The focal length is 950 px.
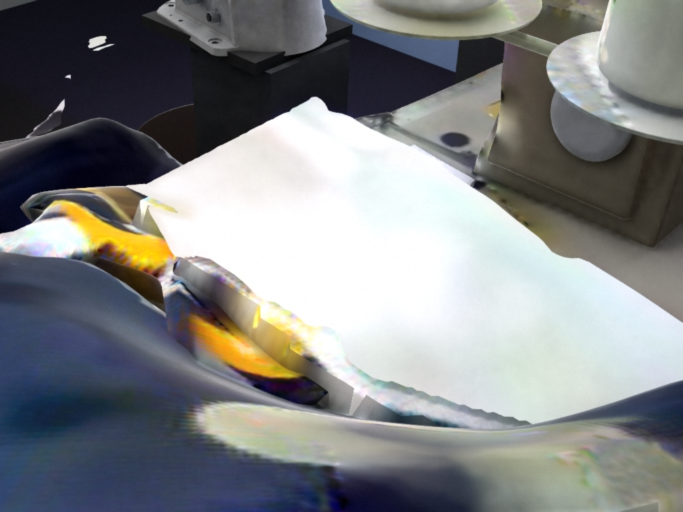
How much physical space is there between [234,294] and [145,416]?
258 mm

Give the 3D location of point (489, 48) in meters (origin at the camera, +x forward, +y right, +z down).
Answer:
(1.615, 0.250, -0.352)

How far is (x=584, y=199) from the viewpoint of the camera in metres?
0.84

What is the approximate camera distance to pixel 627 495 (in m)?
0.38

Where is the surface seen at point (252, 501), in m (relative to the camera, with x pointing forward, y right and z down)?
(0.319, -0.030, 0.082)

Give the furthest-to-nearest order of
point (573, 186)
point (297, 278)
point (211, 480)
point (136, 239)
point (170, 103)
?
point (170, 103) > point (573, 186) > point (136, 239) > point (297, 278) > point (211, 480)

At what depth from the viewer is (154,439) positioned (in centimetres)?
38.4

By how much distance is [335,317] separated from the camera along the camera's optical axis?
0.63 meters

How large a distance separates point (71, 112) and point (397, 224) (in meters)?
2.05

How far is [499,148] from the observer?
88.5cm

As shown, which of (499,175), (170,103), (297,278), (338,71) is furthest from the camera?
(170,103)

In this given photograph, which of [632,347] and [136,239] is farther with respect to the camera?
[136,239]

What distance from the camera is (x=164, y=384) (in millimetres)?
460

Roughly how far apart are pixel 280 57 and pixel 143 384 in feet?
2.39

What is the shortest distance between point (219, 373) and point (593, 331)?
0.814 ft

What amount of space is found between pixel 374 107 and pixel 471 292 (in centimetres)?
207.0

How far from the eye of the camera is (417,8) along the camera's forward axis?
545 millimetres

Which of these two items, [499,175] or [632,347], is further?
[499,175]

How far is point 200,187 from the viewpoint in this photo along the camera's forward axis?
2.507ft

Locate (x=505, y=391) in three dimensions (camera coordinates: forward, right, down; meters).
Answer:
(0.582, 0.100, 0.083)

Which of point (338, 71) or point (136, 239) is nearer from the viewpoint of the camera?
point (136, 239)

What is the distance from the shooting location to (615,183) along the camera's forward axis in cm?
81.4

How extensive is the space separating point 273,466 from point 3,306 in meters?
0.24
